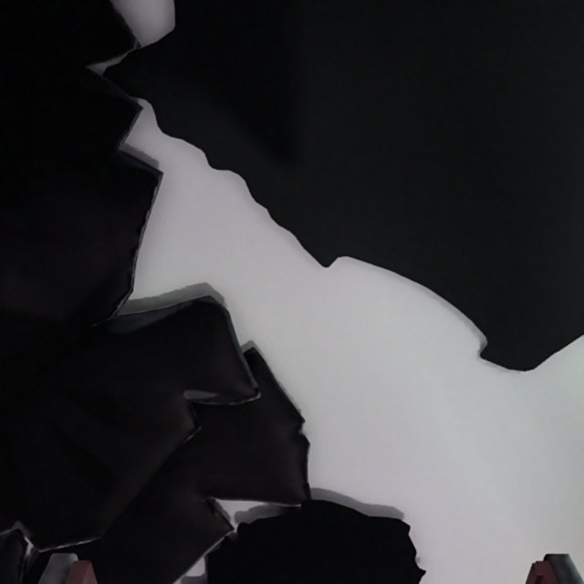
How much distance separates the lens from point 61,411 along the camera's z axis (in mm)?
220

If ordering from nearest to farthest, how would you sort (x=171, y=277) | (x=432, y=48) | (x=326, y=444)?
(x=432, y=48) < (x=171, y=277) < (x=326, y=444)

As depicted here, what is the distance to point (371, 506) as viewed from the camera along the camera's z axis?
248 millimetres

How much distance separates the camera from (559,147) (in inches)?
7.81

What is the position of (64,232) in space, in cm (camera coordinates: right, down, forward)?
(-7.8, -2.1, 19.8)

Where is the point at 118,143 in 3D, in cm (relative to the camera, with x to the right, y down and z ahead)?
(-6.0, -5.2, 20.0)

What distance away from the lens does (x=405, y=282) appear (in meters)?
0.22

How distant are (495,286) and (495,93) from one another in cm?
6.9

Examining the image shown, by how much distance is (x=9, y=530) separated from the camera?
238 mm

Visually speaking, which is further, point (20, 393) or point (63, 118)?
point (20, 393)

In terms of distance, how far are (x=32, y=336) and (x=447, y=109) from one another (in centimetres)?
16.7

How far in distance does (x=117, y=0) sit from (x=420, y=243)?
0.439 ft

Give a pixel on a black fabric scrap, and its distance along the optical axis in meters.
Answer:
(230, 456), 0.232 meters

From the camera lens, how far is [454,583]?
0.26m

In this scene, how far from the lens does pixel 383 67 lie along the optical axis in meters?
0.19

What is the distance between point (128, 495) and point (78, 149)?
0.14 meters

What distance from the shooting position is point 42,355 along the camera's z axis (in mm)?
216

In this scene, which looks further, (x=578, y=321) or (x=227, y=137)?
(x=578, y=321)
